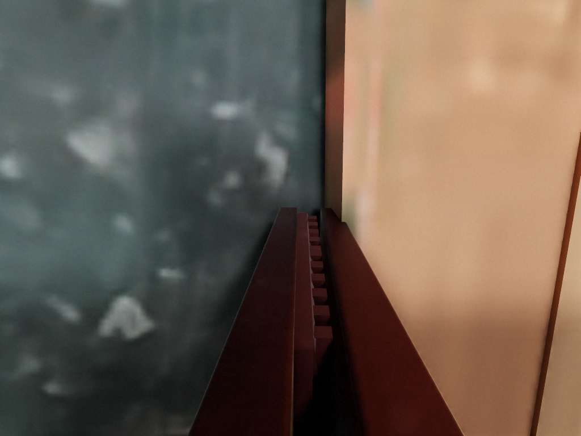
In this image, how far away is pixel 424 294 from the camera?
7.1cm

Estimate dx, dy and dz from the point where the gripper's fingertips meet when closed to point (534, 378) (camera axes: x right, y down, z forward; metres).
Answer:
(0.051, 0.028, 0.000)

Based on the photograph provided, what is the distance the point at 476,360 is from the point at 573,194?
0.130 feet

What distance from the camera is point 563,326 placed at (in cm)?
7.4

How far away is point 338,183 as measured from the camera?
2.66 inches

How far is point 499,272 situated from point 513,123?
30mm

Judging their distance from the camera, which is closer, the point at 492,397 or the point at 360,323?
the point at 360,323

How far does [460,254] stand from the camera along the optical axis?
0.070 metres

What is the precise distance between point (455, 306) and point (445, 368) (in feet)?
0.048

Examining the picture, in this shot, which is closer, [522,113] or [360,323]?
[360,323]

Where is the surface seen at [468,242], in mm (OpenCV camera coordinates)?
(36, 5, 69)

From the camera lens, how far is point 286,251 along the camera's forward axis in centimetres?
5.3

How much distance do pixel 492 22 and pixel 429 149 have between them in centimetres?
2.4

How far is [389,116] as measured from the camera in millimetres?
63

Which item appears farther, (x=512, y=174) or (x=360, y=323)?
(x=512, y=174)

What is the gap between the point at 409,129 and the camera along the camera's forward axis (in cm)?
6.3

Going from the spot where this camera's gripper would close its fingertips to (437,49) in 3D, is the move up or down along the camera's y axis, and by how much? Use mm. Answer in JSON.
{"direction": "up", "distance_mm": 38}

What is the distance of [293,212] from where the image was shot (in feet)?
0.236

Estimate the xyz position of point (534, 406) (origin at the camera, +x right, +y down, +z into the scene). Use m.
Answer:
(0.056, 0.044, 0.080)

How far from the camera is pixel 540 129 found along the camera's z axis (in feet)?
0.216

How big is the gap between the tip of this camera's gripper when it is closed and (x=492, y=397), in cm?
5.3

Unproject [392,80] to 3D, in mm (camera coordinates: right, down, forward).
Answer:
(18, -24, 61)

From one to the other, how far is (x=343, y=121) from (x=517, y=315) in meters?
0.056

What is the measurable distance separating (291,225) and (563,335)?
0.211ft
